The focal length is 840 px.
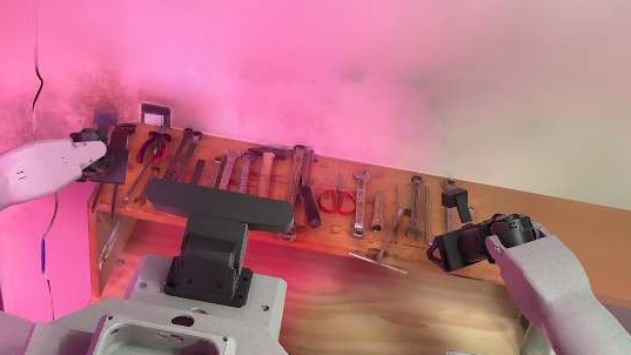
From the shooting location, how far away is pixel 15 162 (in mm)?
1330

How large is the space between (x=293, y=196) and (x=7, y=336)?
33.45 inches

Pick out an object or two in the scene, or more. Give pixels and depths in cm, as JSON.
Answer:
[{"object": "screwdriver", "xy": [307, 191], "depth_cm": 176.6}, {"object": "large spanner", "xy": [360, 207], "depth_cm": 176.5}]

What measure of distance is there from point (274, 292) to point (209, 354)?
22.5 centimetres

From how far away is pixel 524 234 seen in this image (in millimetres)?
1354

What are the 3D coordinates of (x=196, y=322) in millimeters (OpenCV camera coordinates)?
(-121, 148, 851)

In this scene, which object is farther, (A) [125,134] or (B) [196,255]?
(A) [125,134]

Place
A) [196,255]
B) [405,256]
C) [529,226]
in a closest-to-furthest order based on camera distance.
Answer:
[196,255] → [529,226] → [405,256]

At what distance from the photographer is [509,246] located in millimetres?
1356

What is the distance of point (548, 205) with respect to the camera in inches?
74.41

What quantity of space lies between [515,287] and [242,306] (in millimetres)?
520

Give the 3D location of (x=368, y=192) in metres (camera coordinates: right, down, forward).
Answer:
(0.116, 0.032, 1.839)

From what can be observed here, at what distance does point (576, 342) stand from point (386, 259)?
0.553 metres

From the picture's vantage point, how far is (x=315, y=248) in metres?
1.687

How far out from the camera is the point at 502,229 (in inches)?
53.34

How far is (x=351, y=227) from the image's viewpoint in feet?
5.686

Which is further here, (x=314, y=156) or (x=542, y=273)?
(x=314, y=156)

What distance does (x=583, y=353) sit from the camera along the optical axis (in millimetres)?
1167
